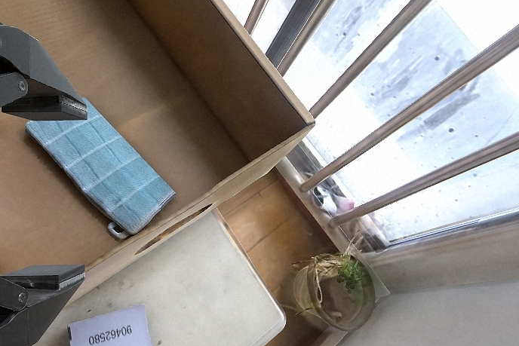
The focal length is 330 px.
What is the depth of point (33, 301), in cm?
11.6
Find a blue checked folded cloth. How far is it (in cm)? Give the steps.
Pixel: (80, 144)
Edge pixels: (74, 184), (123, 138)
Apparent size = √((123 − 74)² + (184 − 138)²) = 67 px
Actual size ≈ 6.4 cm
Depth = focal length × actual size / apparent size = 330 × 6.4 / 67 = 31.5 cm
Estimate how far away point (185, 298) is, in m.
0.304
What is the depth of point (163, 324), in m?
0.291
